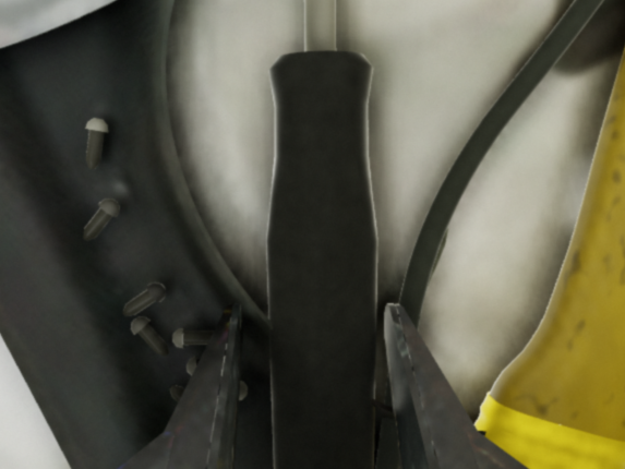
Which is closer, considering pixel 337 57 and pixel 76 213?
pixel 337 57

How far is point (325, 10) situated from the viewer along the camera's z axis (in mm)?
82

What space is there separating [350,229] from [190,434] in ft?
0.125

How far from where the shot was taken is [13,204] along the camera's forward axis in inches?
3.63

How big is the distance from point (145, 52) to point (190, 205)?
0.028 metres

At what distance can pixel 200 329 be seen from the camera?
0.104 metres

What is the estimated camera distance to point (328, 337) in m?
0.085

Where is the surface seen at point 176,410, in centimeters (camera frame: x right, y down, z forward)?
(-1.9, 2.4, 7.1)

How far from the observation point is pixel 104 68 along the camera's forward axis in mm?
97

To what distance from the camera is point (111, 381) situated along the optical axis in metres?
0.098

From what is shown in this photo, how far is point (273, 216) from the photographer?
0.282 feet

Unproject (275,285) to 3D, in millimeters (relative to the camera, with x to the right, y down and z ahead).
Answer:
(-6, 8, 87)

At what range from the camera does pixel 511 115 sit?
97mm

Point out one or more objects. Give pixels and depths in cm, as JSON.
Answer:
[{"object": "black handled screwdriver", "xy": [316, 316], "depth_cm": 8.4}, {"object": "small screw", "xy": [187, 336], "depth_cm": 10.0}, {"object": "black thin cable", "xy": [425, 251], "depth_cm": 9.8}]

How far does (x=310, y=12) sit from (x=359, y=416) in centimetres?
6.7

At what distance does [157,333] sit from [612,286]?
83mm
